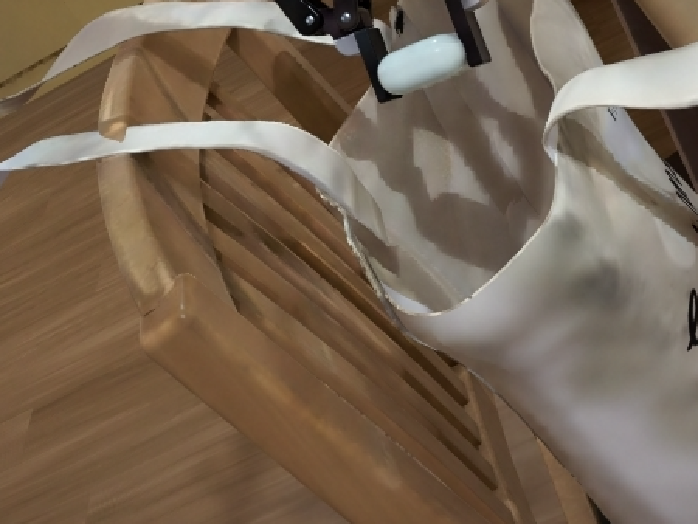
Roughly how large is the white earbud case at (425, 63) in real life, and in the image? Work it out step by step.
Real span ~ 4.4 cm
Edges: (380, 81), (465, 48)
Apparent span = sqrt((465 - 380)**2 + (81 - 48)**2) = 91 px
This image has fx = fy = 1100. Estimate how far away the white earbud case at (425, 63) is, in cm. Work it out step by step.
Depth = focal length * real span / apparent span = 1100 * 4.4 / 91 = 53.2 cm
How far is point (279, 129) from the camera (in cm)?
56.9
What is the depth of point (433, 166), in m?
0.713
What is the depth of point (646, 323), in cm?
52.7
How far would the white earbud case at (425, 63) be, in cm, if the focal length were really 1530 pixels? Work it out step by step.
Depth = focal length * real span / apparent span = 1530 * 4.4 / 91 = 74.0 cm
